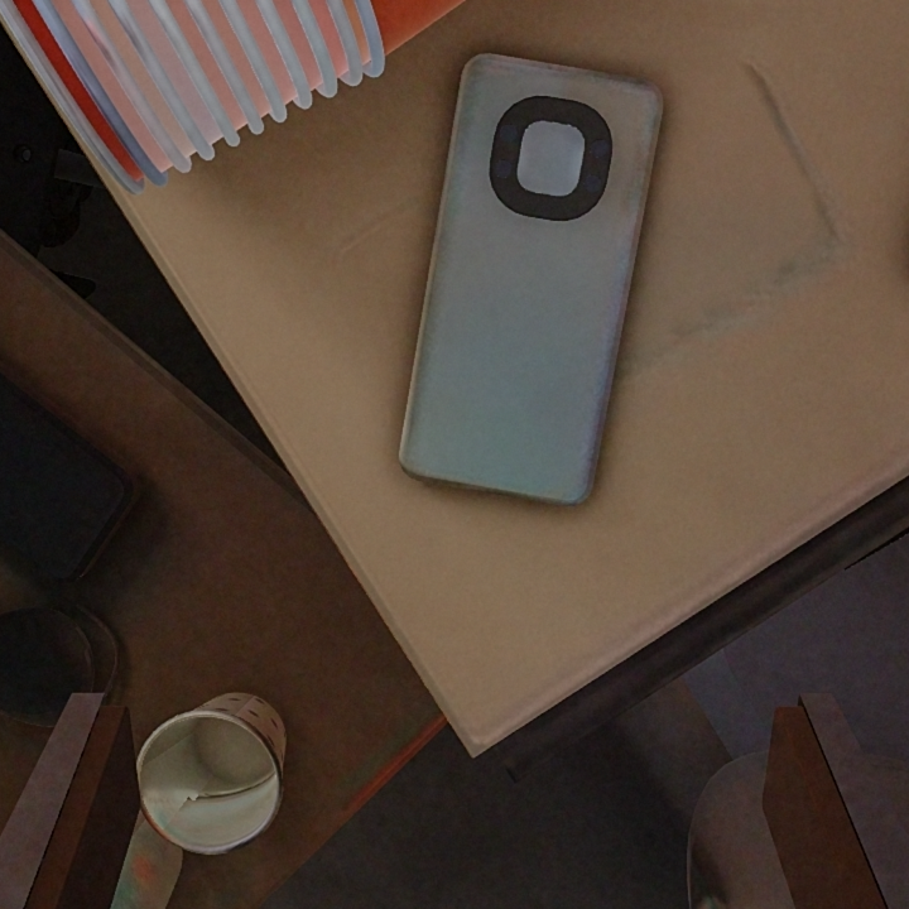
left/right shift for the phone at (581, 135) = Right by 2.0 in.
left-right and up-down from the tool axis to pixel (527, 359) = Right by 1.3 in / down by 3.4 in.
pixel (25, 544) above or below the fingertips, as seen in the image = Above.
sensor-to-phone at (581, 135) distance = 18.9 in.
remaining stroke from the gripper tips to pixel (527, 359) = 13.2 in.
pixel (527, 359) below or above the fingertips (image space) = Above.
